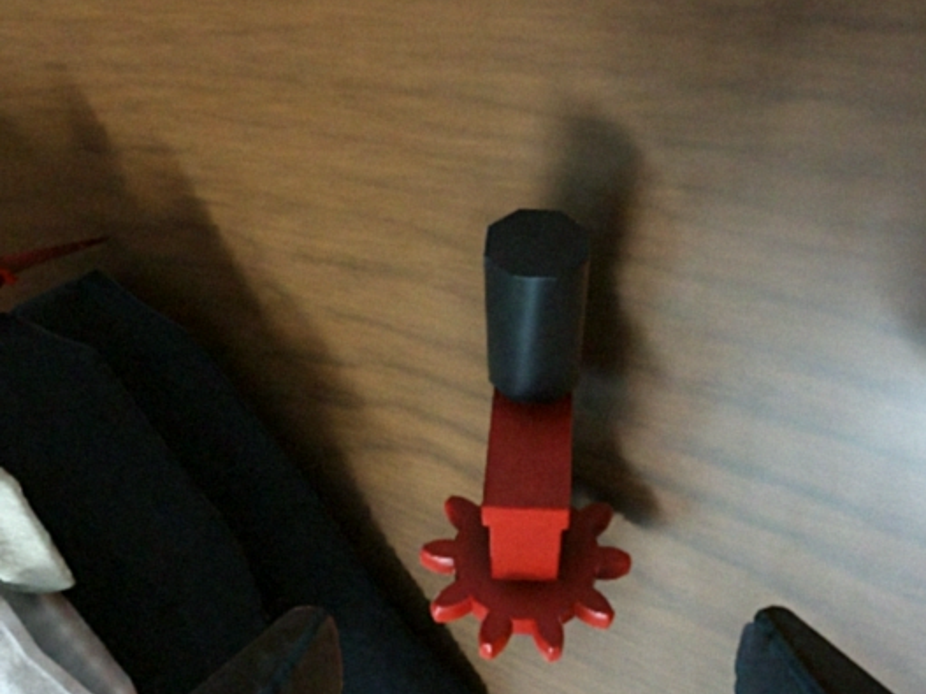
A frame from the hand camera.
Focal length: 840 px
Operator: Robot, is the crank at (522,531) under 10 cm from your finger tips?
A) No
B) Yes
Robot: B) Yes
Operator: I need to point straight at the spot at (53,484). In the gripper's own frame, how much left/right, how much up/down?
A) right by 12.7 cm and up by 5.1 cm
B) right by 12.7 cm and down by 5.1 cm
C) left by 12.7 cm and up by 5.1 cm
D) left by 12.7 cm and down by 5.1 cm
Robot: D) left by 12.7 cm and down by 5.1 cm
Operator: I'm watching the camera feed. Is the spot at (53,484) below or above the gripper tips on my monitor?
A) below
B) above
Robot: B) above
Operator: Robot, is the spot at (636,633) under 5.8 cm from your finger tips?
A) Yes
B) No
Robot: B) No
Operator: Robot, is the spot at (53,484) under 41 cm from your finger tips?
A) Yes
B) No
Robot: A) Yes
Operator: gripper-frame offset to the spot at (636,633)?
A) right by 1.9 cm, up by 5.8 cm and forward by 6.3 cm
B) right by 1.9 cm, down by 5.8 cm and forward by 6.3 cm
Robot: B) right by 1.9 cm, down by 5.8 cm and forward by 6.3 cm
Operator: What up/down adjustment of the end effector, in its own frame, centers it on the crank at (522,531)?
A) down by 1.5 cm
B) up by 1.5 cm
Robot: A) down by 1.5 cm
